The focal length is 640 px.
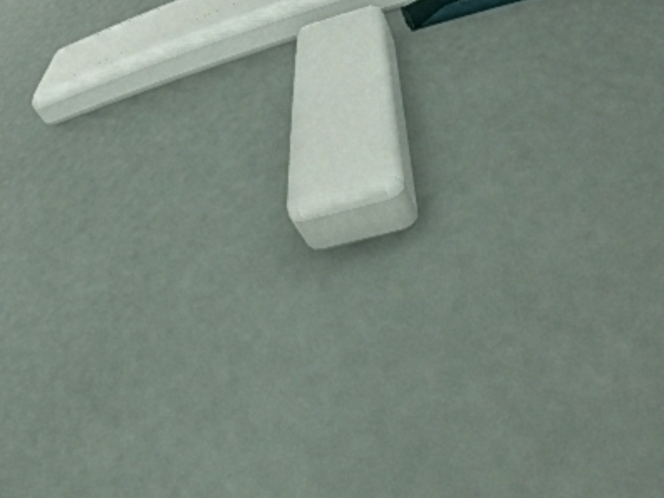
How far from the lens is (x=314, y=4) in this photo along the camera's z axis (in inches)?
14.15

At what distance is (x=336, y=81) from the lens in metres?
0.293

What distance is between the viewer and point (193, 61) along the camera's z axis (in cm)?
39.2

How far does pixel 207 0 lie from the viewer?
0.403 meters

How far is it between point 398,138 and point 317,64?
7.2cm

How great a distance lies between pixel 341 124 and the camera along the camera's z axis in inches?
10.75

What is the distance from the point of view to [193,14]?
39.8 cm

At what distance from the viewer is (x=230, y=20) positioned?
0.374m

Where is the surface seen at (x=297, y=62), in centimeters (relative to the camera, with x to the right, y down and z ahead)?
(-1.9, -9.4, 31.5)

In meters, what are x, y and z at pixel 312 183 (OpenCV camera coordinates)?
(-0.008, -0.027, 0.258)

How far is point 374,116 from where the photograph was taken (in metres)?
0.268

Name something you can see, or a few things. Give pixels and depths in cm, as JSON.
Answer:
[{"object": "off-white block", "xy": [332, 118], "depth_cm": 27.8}]
